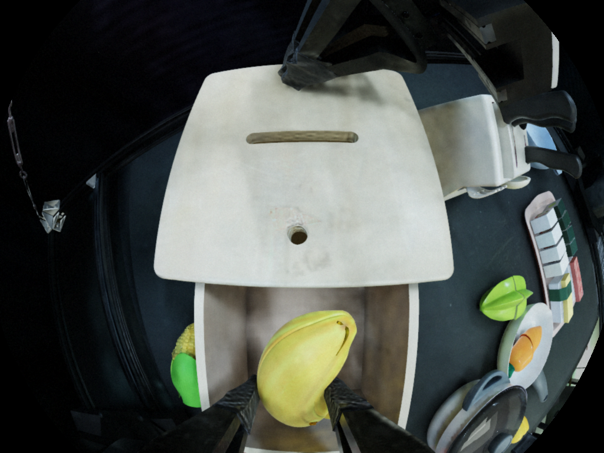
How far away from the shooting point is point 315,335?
7.0cm

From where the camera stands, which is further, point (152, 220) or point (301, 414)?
point (152, 220)

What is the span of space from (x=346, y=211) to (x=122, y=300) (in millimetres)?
274

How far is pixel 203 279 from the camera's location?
8.9 centimetres

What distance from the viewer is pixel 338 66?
8.9 cm

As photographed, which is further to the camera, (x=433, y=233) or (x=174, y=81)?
(x=174, y=81)

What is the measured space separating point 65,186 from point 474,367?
0.639 metres

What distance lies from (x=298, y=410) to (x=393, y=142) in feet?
0.466

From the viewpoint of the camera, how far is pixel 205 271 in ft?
0.295

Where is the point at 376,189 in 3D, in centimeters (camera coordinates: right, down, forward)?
(3.5, -1.8, 9.8)

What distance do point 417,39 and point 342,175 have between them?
0.075 m

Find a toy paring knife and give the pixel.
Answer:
[538,152]

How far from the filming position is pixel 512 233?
19.9cm

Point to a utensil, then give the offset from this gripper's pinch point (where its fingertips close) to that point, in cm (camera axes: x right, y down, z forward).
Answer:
(475, 194), offset (14.4, -10.3, 4.3)

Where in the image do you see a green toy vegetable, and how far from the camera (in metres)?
[498,298], 0.154 metres

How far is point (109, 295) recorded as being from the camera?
0.174 m

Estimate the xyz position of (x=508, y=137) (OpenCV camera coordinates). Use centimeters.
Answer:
(13.5, -5.8, 8.8)

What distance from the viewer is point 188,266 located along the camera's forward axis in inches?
3.56

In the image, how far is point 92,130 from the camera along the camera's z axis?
0.175 m

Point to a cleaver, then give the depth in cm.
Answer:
[518, 112], 6.9 cm

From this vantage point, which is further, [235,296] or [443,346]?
[443,346]

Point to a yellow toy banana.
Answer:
(325,348)
